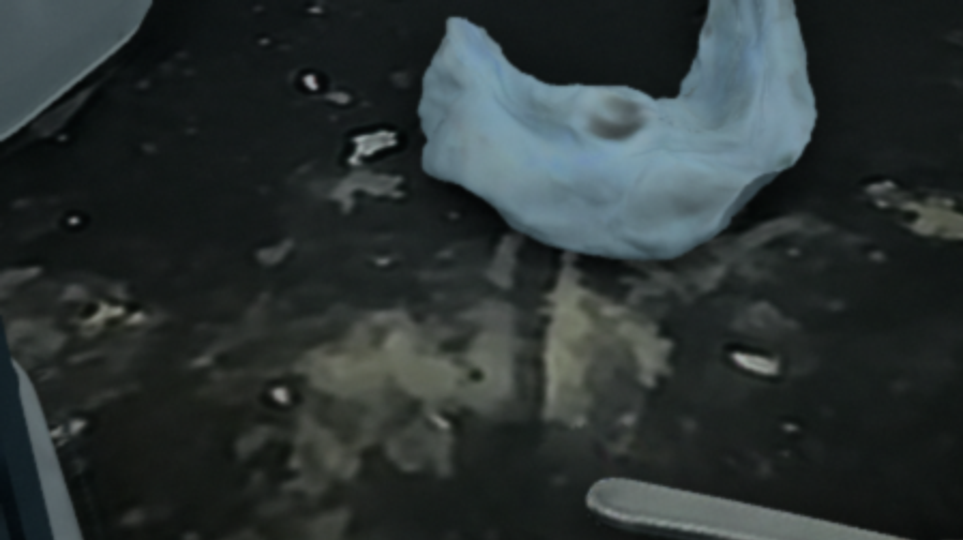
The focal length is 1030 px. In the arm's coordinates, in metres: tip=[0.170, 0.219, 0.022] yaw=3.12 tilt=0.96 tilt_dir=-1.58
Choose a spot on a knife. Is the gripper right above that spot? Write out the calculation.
Knife: at (638, 511)
Going straight down, the gripper lands: below the picture
Gap right in the picture ≈ 0.012 m
Gap up in the picture ≈ 0.028 m
Picture right, in the arm's axes = (cos(yaw), sin(yaw)) = (cos(3.12), sin(3.12)) = (-1.000, 0.022)
Picture up, in the arm's axes = (-sin(yaw), cos(yaw)) = (-0.022, -1.000)
Move = gap right × picture right + gap up × picture up = 0.012 × (-1.000, 0.022) + 0.028 × (-0.022, -1.000) = (-0.013, -0.028) m
Goal = tip + move = (0.170, 0.219) + (-0.013, -0.028) = (0.157, 0.191) m
Length of the move = √((-0.013)² + (-0.028)²) = 0.031 m
Lined up (within 0.02 m)? 0.031 ≥ 0.02, so no
